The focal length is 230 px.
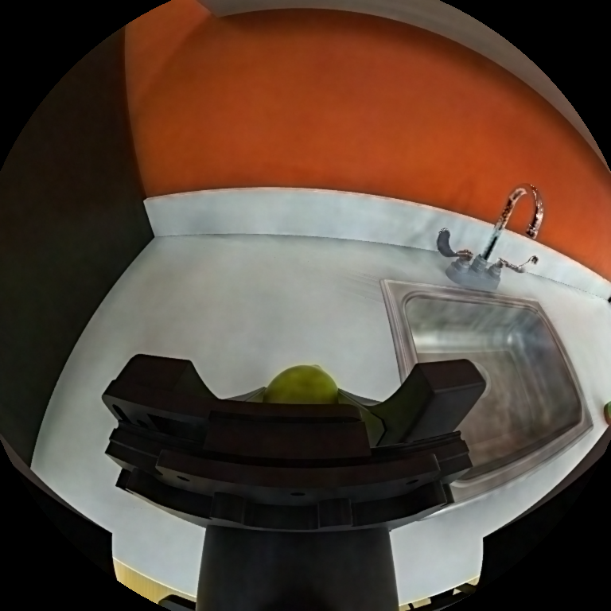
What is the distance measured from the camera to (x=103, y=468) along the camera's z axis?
0.476ft

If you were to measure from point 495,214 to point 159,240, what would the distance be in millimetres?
815

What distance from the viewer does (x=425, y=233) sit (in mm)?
443

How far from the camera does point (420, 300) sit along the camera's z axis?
37.0 cm

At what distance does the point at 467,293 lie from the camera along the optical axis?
1.212 feet

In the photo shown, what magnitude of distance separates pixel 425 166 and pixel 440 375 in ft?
1.517

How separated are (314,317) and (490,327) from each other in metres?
0.429

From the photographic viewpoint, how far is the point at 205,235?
0.473 m

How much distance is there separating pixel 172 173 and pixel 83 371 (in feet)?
1.371

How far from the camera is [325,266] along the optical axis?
0.405m

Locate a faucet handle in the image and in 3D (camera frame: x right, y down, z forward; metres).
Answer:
(442, 248), at (0.241, -0.100, 0.346)

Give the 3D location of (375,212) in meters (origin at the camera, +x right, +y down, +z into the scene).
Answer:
(0.140, -0.188, 0.421)

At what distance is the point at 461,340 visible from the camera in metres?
0.423

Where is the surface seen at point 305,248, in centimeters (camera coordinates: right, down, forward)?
(-0.1, -11.1, 44.1)

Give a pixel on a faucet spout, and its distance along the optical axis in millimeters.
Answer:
(500,223), 304 millimeters

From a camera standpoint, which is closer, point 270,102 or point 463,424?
point 270,102

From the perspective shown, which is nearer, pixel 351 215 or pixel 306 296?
pixel 306 296

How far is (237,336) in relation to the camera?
0.294 metres

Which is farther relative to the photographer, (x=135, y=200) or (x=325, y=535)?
(x=135, y=200)
